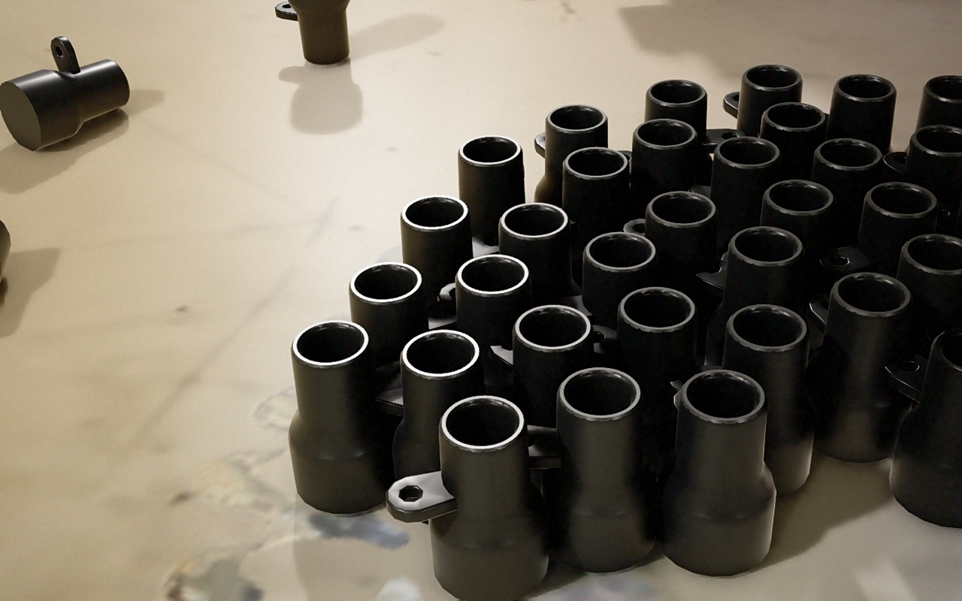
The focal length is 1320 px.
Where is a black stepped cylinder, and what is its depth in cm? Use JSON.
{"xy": [607, 436], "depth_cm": 27.8}
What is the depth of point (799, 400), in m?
0.30
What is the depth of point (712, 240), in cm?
34.3
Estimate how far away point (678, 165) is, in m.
0.37
